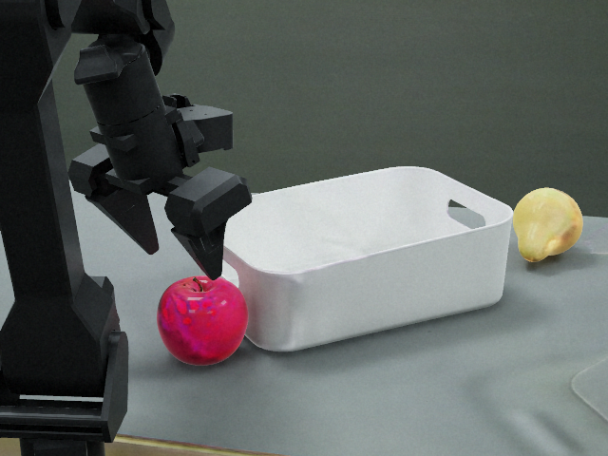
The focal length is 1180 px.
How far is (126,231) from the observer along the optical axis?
1045 mm

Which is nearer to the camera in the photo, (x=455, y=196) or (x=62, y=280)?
(x=62, y=280)

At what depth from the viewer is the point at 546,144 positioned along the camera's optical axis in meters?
2.100

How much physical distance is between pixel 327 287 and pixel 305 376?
0.084 meters

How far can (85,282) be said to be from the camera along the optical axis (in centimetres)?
78.4

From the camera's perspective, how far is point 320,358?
1071 millimetres

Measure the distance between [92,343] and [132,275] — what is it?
490mm

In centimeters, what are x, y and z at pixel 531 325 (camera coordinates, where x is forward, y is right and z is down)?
(113.3, 21.9, 9.4)

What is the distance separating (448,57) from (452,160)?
0.190 meters

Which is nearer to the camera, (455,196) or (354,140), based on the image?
(455,196)

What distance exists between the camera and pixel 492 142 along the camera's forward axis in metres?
2.120

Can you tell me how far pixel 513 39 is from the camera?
2.049m

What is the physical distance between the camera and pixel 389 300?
110.4cm

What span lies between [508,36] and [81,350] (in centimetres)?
143.1

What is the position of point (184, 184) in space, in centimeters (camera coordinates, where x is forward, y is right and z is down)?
(94.3, -9.6, -3.5)

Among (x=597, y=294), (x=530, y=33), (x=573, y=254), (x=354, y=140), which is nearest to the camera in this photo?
(x=597, y=294)

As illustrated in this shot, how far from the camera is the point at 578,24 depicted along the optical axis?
2.016m
